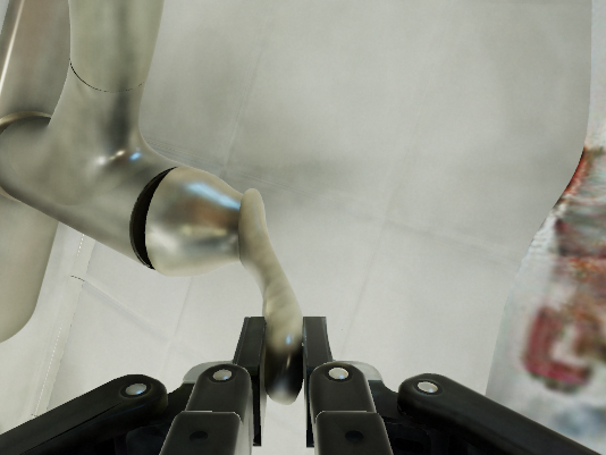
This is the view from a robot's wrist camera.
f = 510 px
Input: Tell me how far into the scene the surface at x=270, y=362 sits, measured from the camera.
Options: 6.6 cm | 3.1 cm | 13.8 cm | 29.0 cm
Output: 13.8 cm
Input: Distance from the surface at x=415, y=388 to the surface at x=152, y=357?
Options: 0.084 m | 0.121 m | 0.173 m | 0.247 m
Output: 0.247 m
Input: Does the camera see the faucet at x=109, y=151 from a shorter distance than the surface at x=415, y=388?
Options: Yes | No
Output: No
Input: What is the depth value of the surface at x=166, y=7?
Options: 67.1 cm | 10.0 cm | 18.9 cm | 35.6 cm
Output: 35.6 cm
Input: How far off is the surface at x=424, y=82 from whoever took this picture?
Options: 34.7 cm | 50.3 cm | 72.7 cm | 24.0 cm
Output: 24.0 cm
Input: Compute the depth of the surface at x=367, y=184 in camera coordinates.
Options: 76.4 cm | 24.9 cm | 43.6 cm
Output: 24.9 cm
